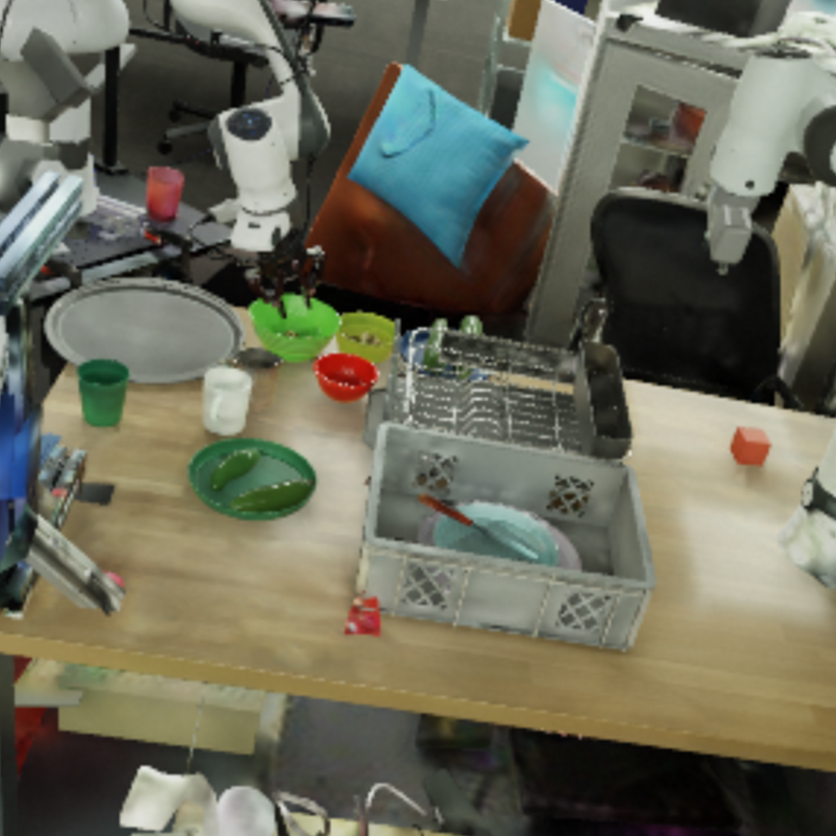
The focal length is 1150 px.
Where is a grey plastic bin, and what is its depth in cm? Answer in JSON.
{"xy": [486, 475], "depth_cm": 175.5}
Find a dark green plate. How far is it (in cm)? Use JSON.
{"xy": [282, 457], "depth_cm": 177.8}
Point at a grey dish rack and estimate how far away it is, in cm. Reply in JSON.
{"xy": [486, 352], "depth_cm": 201.8}
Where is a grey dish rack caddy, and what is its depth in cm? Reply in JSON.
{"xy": [591, 419], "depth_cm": 179.0}
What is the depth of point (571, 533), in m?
1.784
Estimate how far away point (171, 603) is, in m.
1.480
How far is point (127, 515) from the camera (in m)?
1.598
